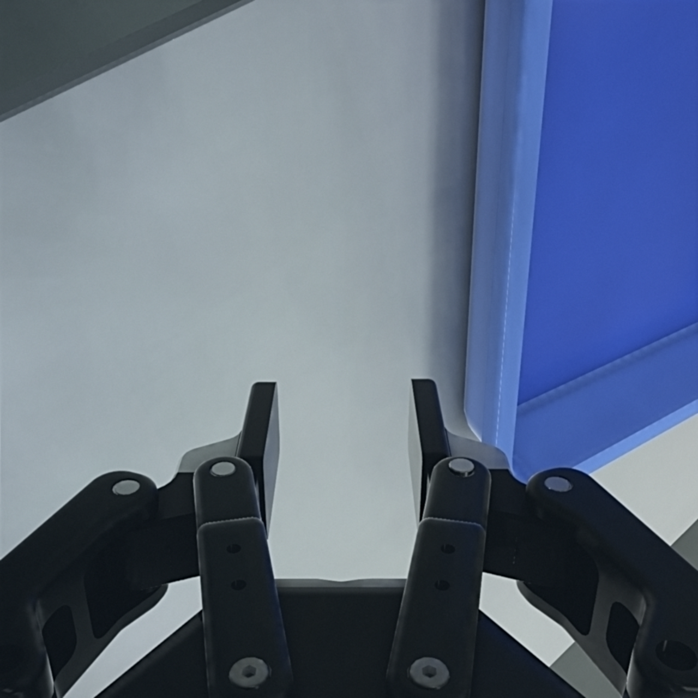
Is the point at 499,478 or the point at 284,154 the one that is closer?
the point at 499,478

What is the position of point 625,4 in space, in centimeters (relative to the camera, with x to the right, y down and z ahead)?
(12.8, -15.9, 38.5)

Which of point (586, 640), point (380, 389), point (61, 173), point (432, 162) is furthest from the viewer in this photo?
point (380, 389)

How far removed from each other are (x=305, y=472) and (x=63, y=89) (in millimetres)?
195

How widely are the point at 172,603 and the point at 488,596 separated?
22.9 centimetres

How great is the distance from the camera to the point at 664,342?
0.518 metres

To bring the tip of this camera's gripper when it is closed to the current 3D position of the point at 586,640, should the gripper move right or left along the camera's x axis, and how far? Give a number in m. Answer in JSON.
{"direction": "right", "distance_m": 0.046}

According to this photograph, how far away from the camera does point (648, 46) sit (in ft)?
1.332

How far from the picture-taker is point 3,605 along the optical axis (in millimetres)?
134

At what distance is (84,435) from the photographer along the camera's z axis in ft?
0.993

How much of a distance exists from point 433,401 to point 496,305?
16.0cm

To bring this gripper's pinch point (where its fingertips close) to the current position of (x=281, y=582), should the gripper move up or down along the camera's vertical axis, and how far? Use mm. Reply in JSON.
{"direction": "down", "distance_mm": 24}

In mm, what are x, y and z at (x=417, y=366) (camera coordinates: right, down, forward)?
(33, 8, 397)

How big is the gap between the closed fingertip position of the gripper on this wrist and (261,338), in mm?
126

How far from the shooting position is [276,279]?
0.329m

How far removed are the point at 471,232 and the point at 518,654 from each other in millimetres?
278

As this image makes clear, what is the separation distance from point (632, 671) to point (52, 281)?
0.217m

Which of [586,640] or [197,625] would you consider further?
[586,640]

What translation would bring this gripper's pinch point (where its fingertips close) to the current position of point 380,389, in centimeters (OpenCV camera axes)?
(1.6, 0.2, 17.2)

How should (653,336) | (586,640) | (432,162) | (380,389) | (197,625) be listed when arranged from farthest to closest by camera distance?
(653,336) > (380,389) > (432,162) > (586,640) > (197,625)

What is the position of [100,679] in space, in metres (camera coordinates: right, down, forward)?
(-0.104, 0.138, 0.349)

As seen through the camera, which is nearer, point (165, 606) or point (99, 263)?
point (99, 263)

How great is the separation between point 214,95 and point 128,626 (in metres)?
0.217

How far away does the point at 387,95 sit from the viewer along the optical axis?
32.9cm

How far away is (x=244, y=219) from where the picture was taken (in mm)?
310

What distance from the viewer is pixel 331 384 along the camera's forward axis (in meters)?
0.367

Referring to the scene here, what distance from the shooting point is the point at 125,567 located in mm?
165
